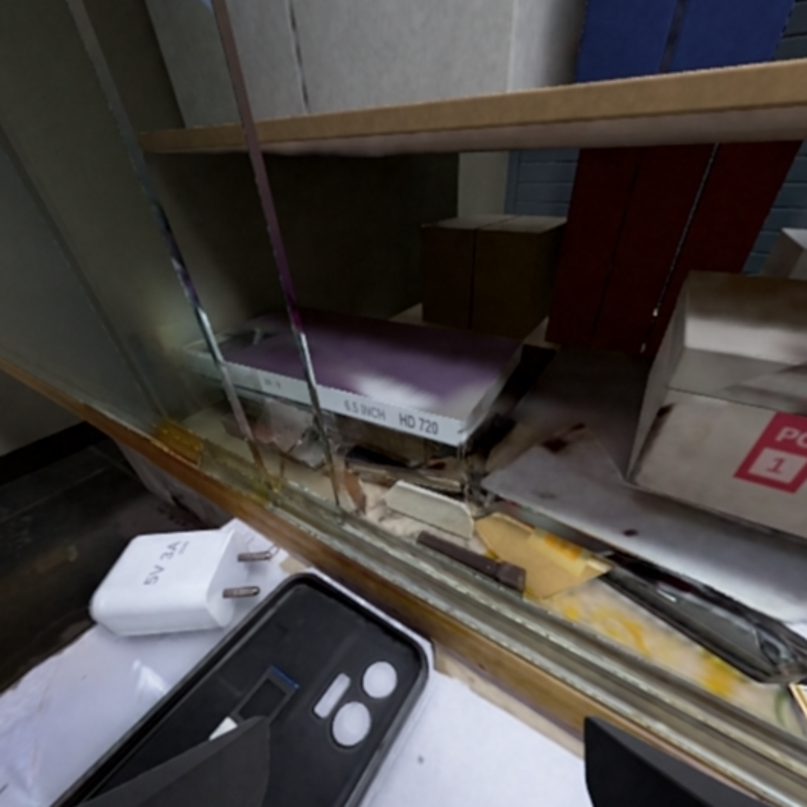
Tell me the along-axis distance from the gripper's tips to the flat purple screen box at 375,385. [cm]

11.4 centimetres

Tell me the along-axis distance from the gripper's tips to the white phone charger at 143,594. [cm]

7.4 centimetres

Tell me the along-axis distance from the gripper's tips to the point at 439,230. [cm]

28.9 centimetres

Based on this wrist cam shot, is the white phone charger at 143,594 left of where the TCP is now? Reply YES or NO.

YES

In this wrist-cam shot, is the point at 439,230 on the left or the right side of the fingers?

right

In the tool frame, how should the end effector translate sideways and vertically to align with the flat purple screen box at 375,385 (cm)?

left: 2.8 centimetres and up: 9.6 centimetres

